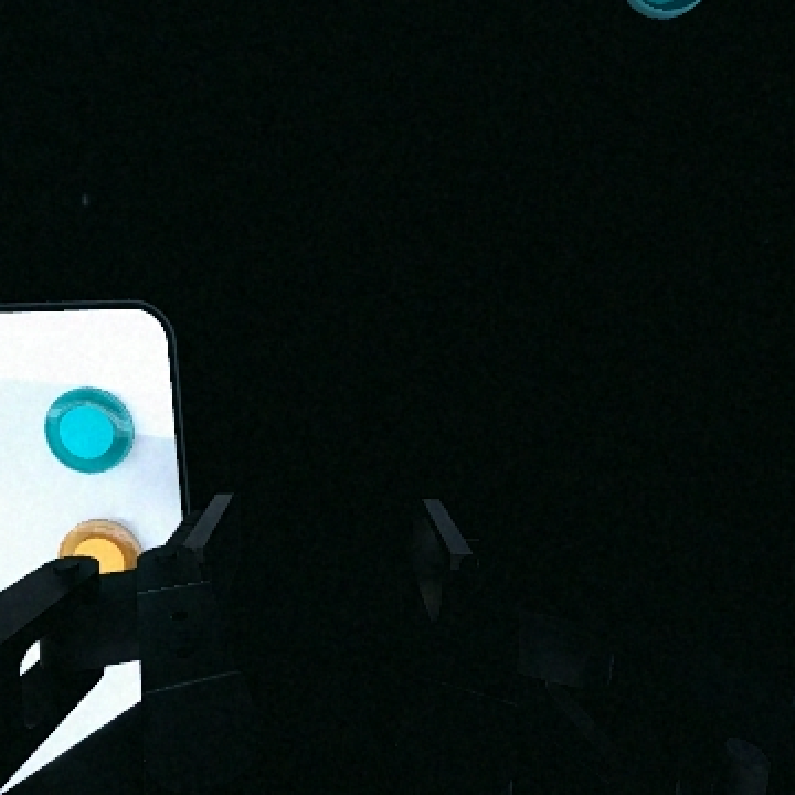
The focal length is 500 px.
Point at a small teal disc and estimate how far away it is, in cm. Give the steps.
Position in the image: (76, 416)
Edges: (69, 391), (109, 470)
Size in the image = sqrt((109 - 69)**2 + (470 - 391)**2) = 89 px
Real size ~ 3.0 cm
Distance = focal length * real size / size in the image = 500 * 3.0 / 89 = 16.9 cm
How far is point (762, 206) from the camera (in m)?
0.166
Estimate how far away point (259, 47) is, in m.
0.160
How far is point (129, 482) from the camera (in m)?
0.178
